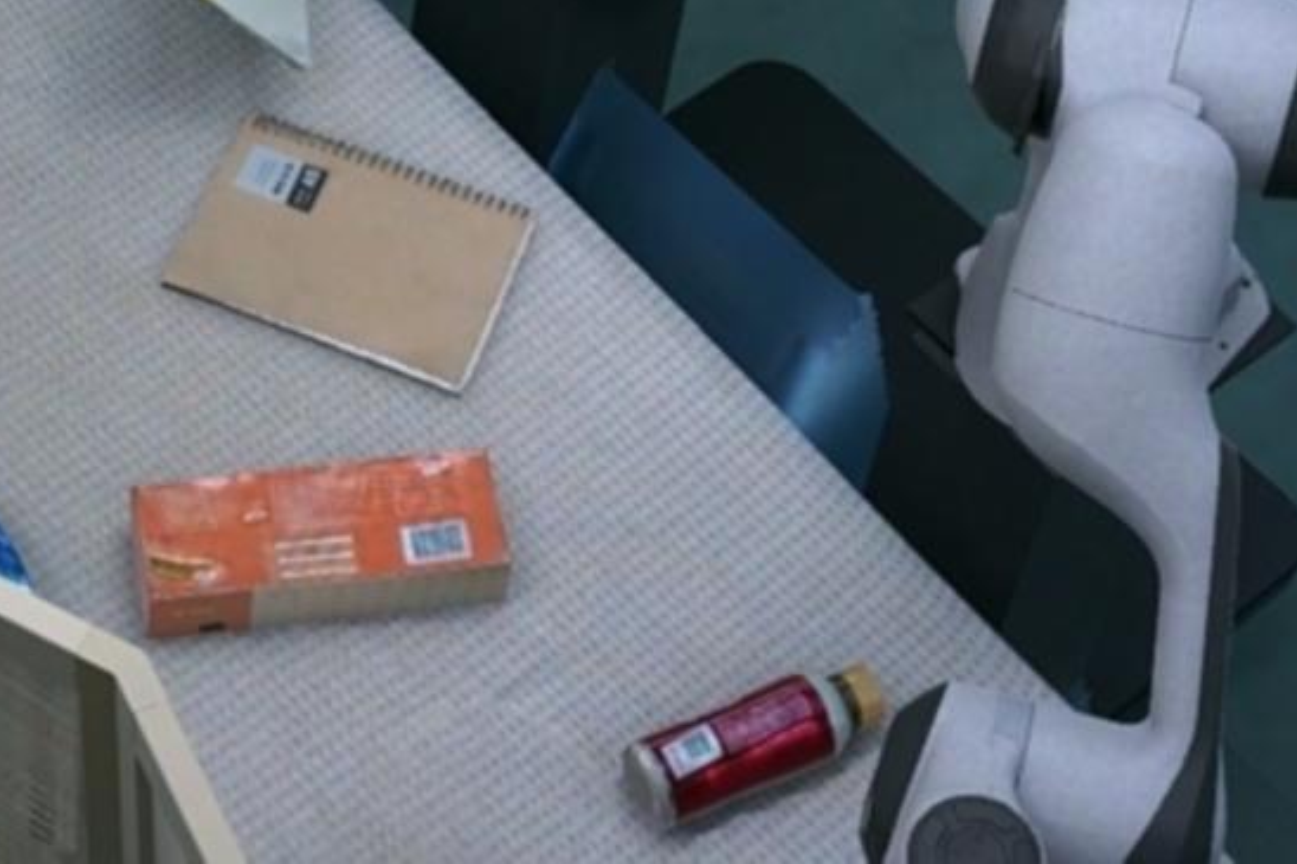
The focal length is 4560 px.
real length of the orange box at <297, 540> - 23 centimetres
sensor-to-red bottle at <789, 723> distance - 281 centimetres
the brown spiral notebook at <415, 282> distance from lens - 304 centimetres
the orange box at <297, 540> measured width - 10 centimetres
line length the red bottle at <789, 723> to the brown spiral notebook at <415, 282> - 42 centimetres
